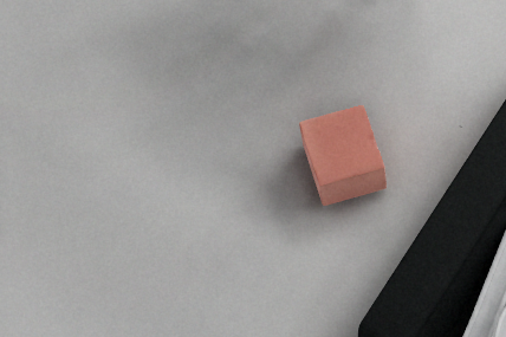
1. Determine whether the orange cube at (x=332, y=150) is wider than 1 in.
yep
